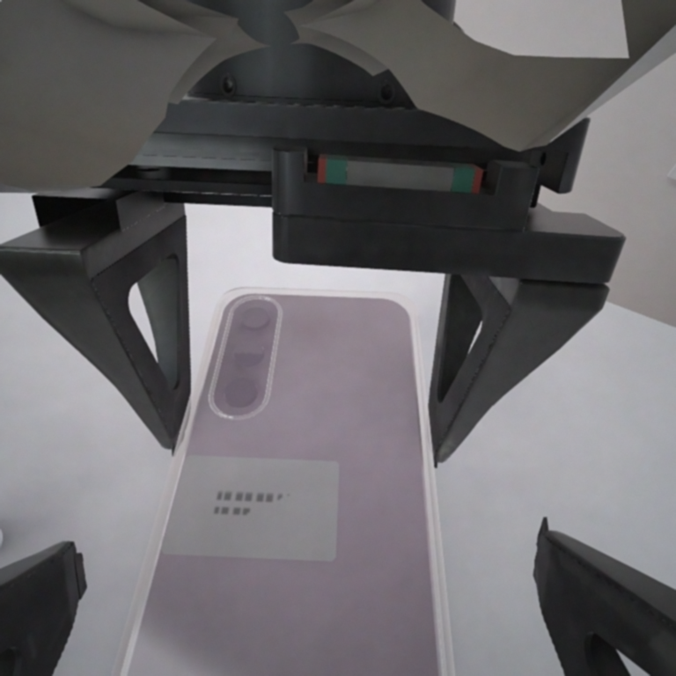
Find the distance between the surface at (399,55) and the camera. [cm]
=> Around 1.6 centimeters.
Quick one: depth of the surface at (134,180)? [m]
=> Around 0.105 meters.
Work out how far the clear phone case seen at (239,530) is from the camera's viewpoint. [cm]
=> Around 12.2 centimeters.
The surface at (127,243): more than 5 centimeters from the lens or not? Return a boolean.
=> True
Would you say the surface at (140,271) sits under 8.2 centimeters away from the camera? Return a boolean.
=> False
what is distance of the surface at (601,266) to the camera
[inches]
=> Around 3.5 inches.
